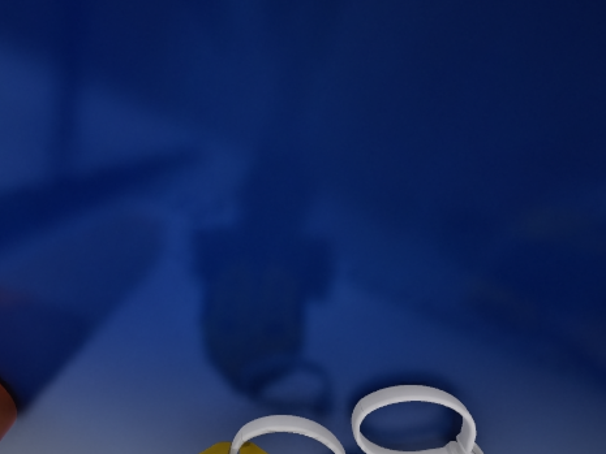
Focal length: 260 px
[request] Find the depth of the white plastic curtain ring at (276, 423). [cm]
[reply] About 8.2 centimeters.
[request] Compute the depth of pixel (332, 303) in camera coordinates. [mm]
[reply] About 84 millimeters.
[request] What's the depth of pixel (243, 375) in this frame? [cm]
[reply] About 9.2 centimeters.
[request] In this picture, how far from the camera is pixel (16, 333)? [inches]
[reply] About 3.0 inches.
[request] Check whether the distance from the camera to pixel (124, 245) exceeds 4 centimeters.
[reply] Yes.
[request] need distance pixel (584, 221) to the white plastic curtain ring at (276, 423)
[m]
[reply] About 0.105 meters.
